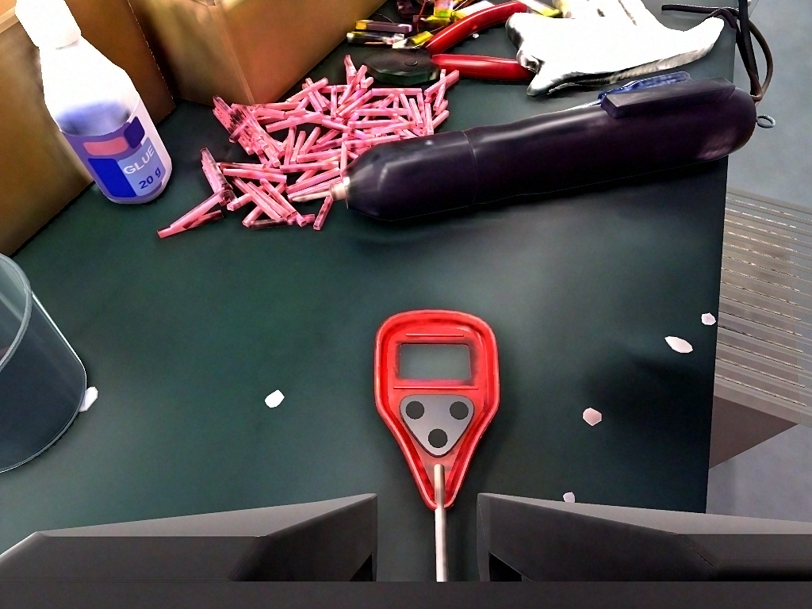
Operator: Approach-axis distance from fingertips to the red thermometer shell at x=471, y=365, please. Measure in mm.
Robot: 70 mm.
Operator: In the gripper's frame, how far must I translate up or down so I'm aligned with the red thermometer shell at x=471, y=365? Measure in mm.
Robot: Up by 23 mm.
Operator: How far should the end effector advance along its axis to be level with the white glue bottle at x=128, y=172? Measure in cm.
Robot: 10.5 cm.
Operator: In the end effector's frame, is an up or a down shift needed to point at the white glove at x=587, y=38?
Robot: Up.
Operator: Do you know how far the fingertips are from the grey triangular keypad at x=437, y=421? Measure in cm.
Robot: 5.7 cm.
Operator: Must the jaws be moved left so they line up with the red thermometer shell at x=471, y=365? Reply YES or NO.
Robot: NO.
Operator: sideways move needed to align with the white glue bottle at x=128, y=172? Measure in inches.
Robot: Left by 4.9 in.
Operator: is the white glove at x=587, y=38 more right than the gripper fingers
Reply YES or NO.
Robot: YES.
